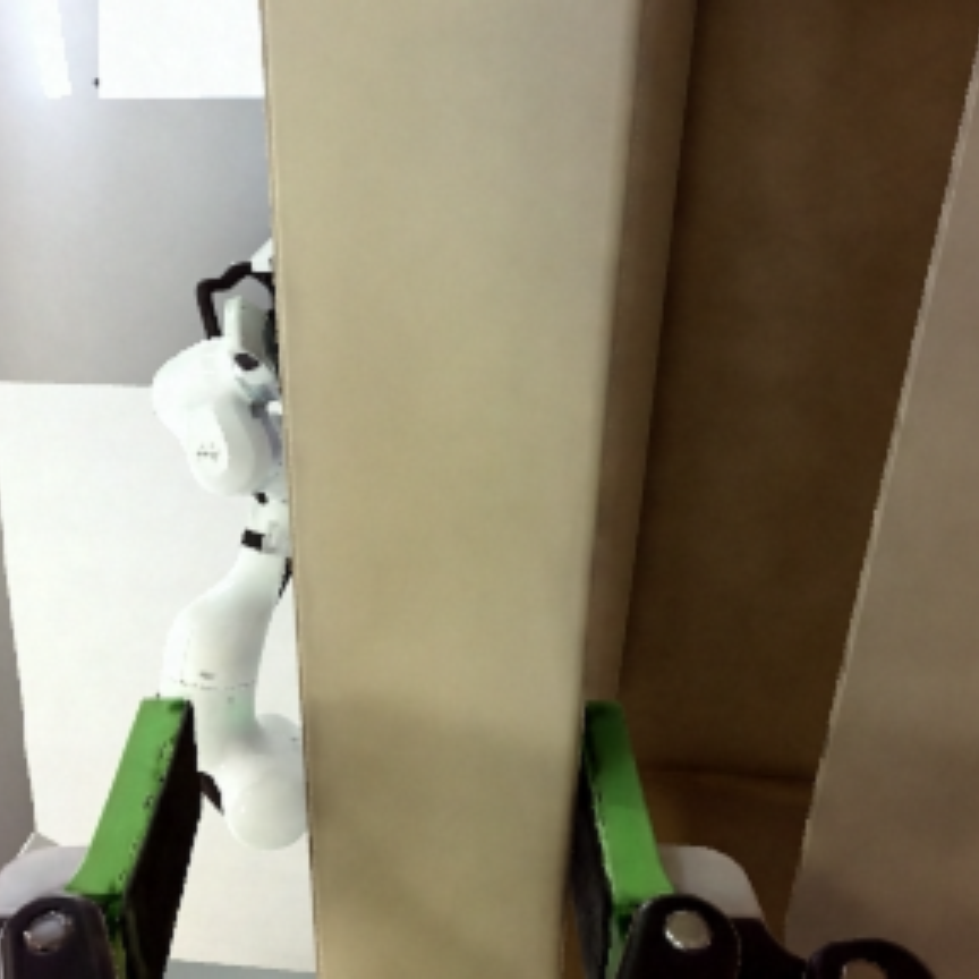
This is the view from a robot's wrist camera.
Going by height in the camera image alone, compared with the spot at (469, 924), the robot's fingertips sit higher.
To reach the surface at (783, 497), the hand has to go right.
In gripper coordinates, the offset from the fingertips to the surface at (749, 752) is 13.8 cm to the right, 16.0 cm down and 17.2 cm forward.
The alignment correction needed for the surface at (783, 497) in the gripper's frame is 13.4 cm to the right and 5.0 cm down.
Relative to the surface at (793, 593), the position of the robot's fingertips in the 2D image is lower.
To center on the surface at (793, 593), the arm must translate right.
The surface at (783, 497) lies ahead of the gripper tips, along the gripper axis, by 17.6 cm.
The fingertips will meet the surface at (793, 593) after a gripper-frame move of 14.3 cm to the right, 8.7 cm down and 17.4 cm forward.
